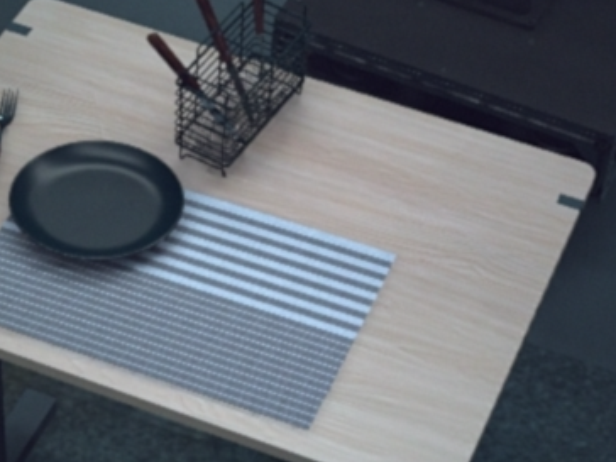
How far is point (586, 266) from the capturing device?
3431mm

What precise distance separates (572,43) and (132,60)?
32.12 inches

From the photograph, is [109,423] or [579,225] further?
[579,225]

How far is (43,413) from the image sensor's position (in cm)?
308.1

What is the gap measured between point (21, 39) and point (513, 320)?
2.565ft

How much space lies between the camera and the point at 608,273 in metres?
3.423

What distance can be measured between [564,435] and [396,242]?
79.6 cm

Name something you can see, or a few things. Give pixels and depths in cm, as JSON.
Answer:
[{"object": "striped placemat", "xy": [281, 344], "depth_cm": 234.8}, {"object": "black wire utensil holder", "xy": [268, 117], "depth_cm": 257.6}, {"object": "black round plate", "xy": [85, 190], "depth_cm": 249.6}]

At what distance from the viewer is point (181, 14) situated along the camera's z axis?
12.595ft

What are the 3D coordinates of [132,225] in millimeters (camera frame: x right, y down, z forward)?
(-211, -6, 2457)

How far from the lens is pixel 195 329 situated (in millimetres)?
2356

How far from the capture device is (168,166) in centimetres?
251.2

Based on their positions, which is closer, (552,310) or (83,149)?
(83,149)

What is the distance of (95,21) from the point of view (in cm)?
274.9

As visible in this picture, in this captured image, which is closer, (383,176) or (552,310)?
(383,176)

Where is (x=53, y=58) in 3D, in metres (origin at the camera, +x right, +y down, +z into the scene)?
(-0.336, -0.227, 2.688)

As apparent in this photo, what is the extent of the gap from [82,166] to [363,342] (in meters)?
0.433

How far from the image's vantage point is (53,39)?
2.715 m
